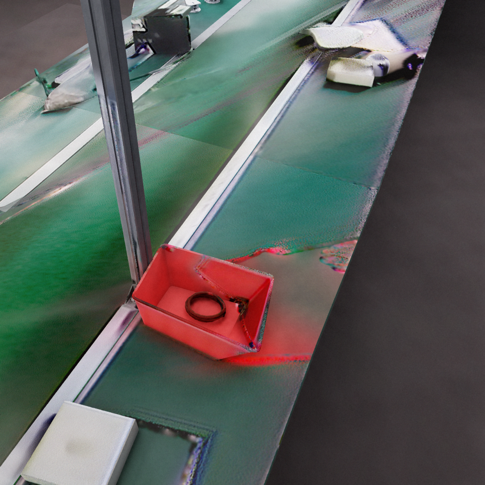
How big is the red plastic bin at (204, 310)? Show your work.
True size ≈ 25.5 cm
Opposite edges: (136, 285), (265, 323)
Size in pixels = √((265 − 136)² + (323 − 285)²) = 134 px
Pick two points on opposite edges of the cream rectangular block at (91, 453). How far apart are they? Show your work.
True size ≈ 13.3 cm
Opposite edges: (40, 440), (125, 463)
Size in pixels = √((125 − 40)² + (463 − 440)²) = 88 px
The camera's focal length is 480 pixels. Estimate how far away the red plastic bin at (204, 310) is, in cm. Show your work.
Depth = focal length × true size / size in pixels = 480 × 25.5 / 134 = 91.3 cm
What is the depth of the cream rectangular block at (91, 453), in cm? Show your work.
Depth = focal length × true size / size in pixels = 480 × 13.3 / 88 = 72.5 cm
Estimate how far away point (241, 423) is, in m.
0.806
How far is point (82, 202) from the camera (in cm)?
117.7
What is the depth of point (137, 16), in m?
1.655
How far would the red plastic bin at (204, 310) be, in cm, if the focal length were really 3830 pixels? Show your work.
Depth = focal length × true size / size in pixels = 3830 × 25.5 / 134 = 728.8 cm
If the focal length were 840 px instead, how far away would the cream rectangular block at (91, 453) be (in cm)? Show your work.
Depth = focal length × true size / size in pixels = 840 × 13.3 / 88 = 127.0 cm
